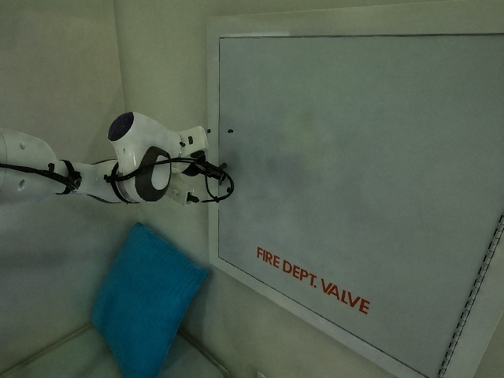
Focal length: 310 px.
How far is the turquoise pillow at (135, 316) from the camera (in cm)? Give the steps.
True size ≈ 45.8 cm
Edge pixels: (115, 359), (171, 245)
Apparent size = sqrt((171 - 115)^2 + (359 - 245)^2) = 127 px
Depth = focal length * true size / apparent size = 310 * 45.8 / 127 = 111.8 cm
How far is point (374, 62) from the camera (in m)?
0.559
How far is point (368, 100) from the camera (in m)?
0.583
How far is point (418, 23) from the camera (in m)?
0.500
